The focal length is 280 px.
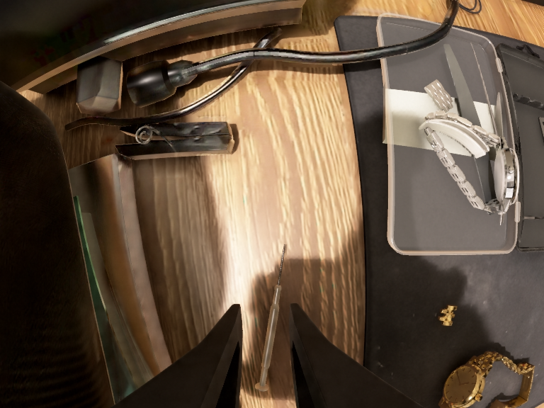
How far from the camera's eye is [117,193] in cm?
12.0

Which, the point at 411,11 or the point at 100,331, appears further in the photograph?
the point at 411,11

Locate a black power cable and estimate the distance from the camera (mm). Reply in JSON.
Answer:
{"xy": [161, 74], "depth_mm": 115}

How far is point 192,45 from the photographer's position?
0.14 metres

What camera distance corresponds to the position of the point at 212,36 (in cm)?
13.6

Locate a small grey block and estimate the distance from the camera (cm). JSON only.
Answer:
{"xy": [98, 73], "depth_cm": 11.4}

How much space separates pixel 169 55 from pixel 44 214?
0.11 meters

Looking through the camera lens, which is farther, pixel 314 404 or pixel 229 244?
pixel 229 244

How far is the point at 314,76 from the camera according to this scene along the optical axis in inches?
5.11

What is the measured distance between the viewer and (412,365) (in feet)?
0.38

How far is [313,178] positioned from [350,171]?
0.058 feet

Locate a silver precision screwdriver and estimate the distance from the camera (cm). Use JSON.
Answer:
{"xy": [265, 363], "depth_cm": 11.9}

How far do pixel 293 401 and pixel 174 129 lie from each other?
15.0 cm

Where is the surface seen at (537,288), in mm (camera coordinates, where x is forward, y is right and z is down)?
(110, 160, 51)

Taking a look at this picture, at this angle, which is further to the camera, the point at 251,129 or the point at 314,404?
the point at 251,129

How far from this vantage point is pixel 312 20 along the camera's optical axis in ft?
0.43

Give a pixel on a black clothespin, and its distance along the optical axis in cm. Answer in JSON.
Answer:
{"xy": [192, 139], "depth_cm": 12.3}

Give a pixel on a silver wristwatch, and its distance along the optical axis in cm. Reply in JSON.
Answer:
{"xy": [450, 123], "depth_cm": 10.8}

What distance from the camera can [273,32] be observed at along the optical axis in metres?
0.12

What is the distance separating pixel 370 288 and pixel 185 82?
13.1cm

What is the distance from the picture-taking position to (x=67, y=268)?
0.07 metres

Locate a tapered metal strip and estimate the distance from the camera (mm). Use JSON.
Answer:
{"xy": [458, 78], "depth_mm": 111}

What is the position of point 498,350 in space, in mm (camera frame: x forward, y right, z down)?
(110, 132, 85)
